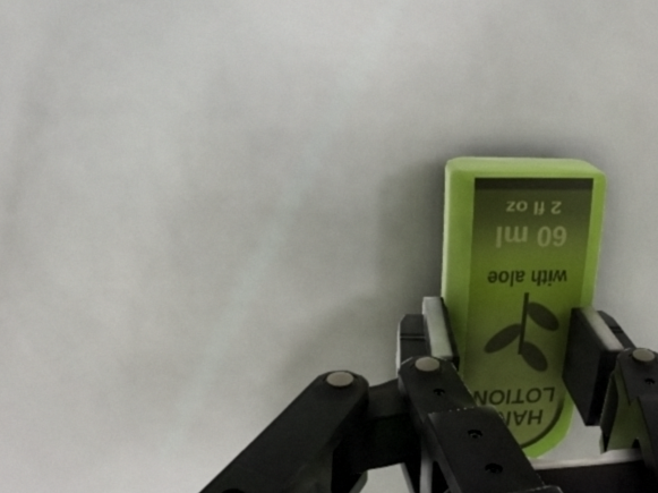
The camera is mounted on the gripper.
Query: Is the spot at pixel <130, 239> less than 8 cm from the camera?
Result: no
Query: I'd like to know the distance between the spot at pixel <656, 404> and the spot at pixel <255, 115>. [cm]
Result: 12.8 cm
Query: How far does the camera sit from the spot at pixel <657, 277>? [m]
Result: 0.170 m
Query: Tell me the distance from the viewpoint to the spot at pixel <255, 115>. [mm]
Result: 165 mm
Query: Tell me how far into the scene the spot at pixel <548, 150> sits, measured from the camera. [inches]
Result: 6.3 in
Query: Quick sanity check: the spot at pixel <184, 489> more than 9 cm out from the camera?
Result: yes
